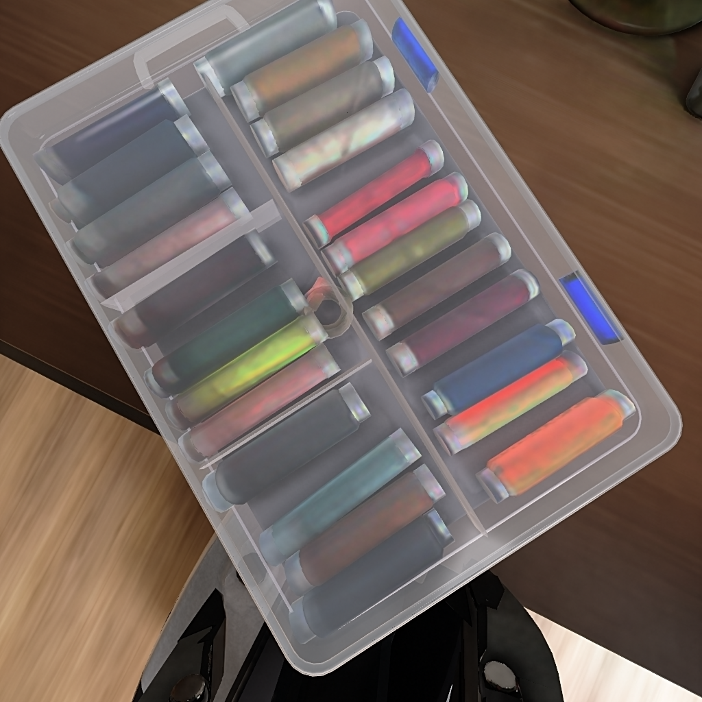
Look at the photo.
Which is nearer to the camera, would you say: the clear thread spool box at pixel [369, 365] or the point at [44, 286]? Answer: The clear thread spool box at pixel [369, 365]
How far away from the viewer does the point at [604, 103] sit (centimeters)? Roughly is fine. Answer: 16 centimeters
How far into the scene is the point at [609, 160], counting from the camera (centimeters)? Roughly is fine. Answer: 16 centimeters
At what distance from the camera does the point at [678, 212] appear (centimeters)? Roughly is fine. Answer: 16 centimeters
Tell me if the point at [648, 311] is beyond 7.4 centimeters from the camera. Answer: Yes
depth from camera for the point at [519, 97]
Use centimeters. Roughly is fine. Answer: 16 centimeters
